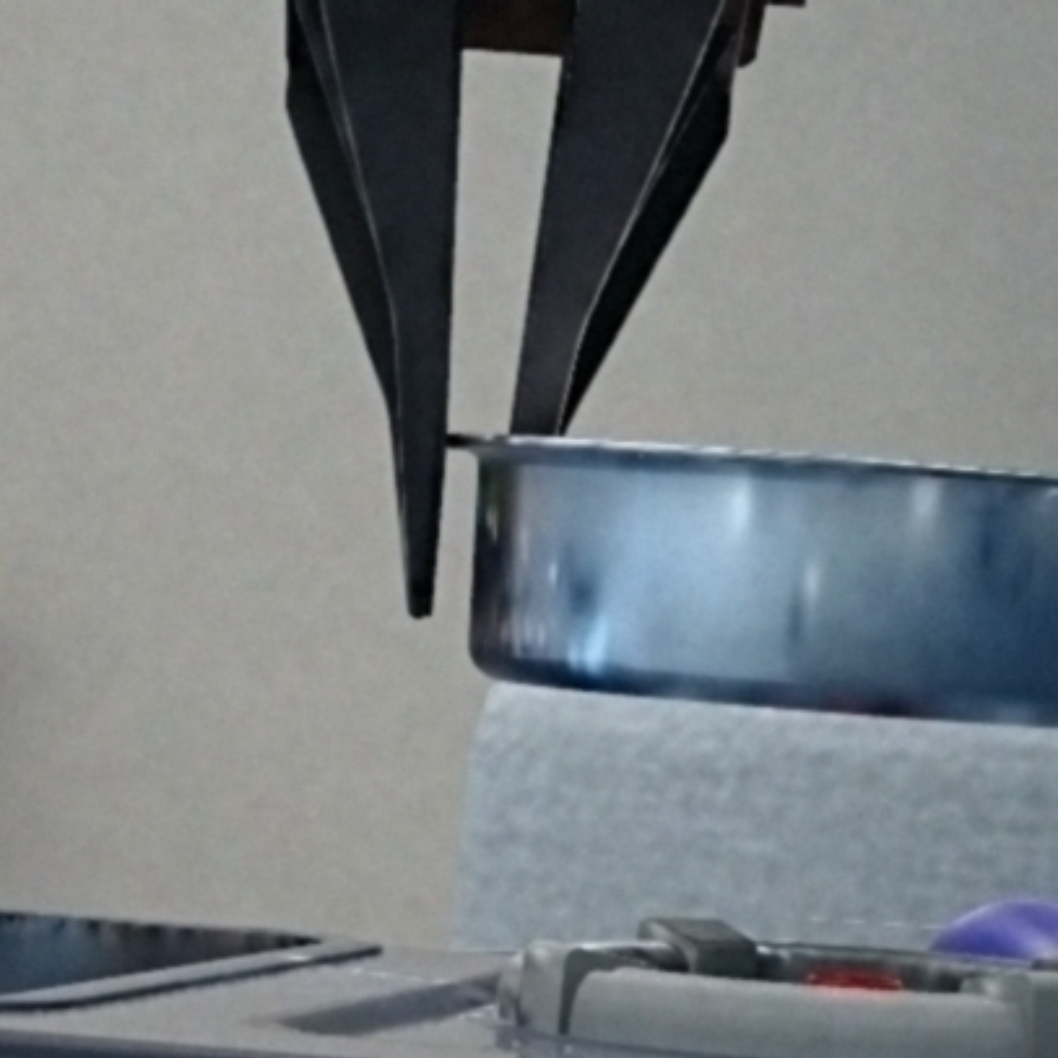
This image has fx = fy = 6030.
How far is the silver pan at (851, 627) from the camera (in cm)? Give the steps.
Actual size ≈ 3.1 cm
Opposite edges: (742, 706), (762, 450)
Apparent size = √((762 - 742)² + (706 - 450)²) = 257 px
Distance = focal length × actual size / apparent size = 6030 × 3.1 / 257 = 72.7 cm
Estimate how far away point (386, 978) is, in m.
0.750
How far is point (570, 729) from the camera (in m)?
1.325
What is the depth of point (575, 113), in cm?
72.7
